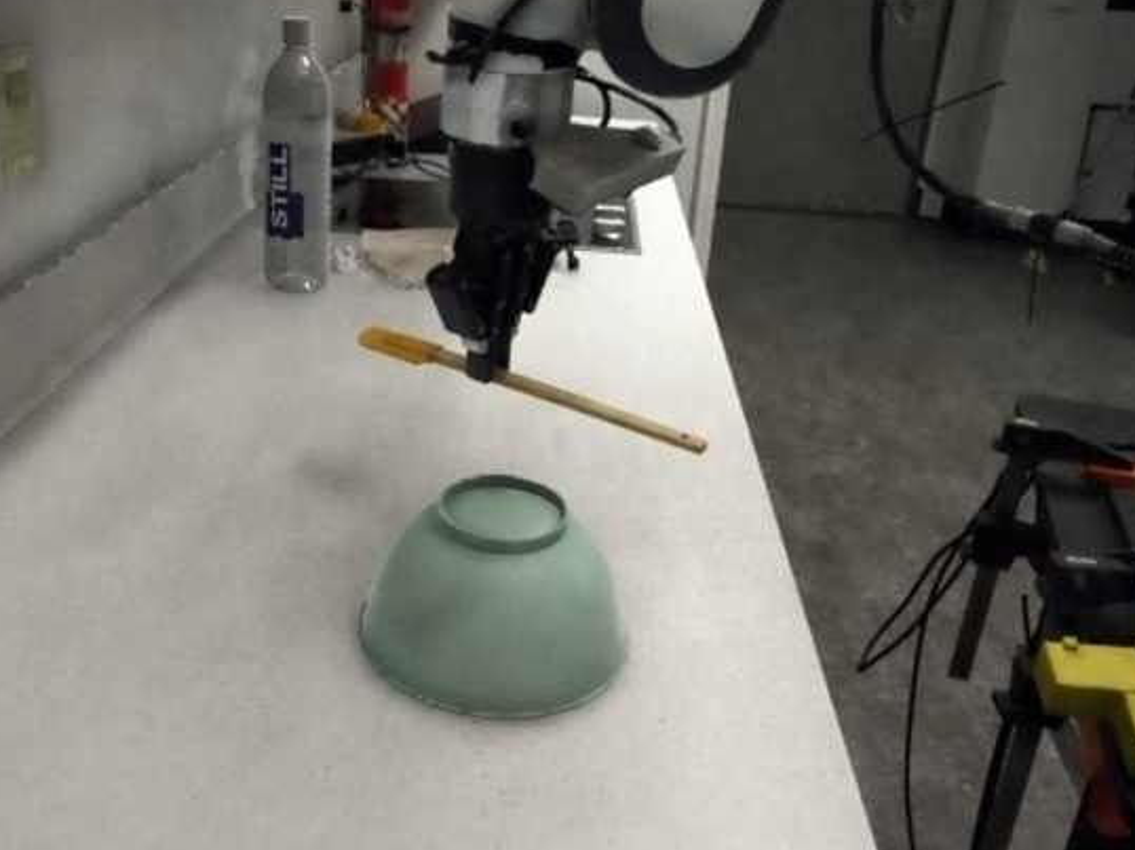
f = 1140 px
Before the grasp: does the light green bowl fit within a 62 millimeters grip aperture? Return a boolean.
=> false
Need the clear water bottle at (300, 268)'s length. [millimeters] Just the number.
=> 260
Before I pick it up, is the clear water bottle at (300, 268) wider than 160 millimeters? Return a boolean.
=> false
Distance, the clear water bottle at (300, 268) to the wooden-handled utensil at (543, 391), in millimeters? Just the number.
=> 509
